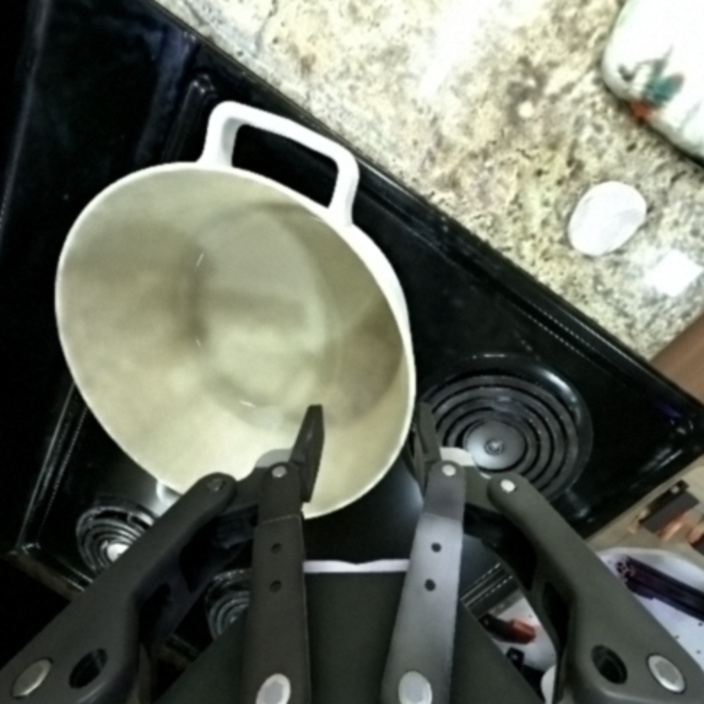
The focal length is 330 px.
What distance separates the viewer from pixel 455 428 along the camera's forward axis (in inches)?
12.28

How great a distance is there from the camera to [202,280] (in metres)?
0.318

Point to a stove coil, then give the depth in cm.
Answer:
(490, 448), 31.2 cm

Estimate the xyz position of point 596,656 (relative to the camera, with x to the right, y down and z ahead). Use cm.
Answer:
(5.2, 6.2, 6.7)

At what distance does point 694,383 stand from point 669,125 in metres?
1.297

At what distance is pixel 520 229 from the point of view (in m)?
0.287

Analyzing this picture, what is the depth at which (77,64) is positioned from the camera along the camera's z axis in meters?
0.223

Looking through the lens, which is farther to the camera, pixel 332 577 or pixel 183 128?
pixel 183 128

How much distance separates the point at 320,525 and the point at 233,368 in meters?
0.225

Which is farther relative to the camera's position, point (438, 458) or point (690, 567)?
point (690, 567)

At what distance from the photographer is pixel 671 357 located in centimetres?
102.4

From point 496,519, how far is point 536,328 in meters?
0.221

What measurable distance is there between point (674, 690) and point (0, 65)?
396 millimetres

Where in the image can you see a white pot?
(296, 316)

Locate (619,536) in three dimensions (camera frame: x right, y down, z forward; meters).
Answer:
(0.380, 0.255, 0.439)

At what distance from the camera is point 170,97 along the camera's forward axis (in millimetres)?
274

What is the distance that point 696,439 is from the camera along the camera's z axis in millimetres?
263

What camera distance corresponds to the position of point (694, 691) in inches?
2.31

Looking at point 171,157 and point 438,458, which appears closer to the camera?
point 438,458
